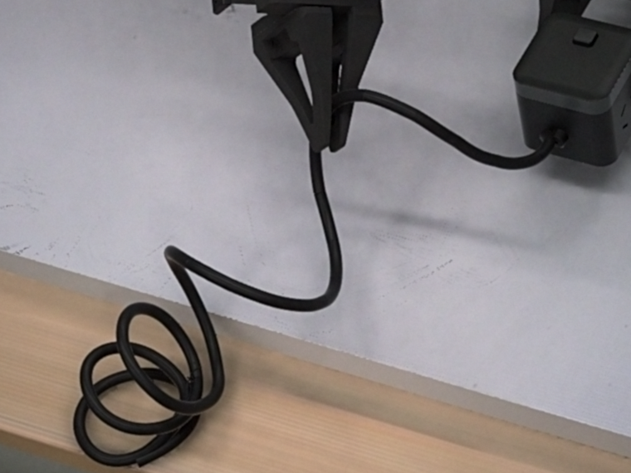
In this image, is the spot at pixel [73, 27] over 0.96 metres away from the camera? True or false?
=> true
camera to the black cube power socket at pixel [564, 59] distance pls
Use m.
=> approx. 1.94 metres
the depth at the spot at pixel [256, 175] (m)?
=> approx. 2.03 metres
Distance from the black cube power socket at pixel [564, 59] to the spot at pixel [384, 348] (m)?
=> approx. 0.19 metres
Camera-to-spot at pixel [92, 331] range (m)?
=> approx. 2.00 metres
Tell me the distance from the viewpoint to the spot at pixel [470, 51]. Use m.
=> approx. 2.08 metres
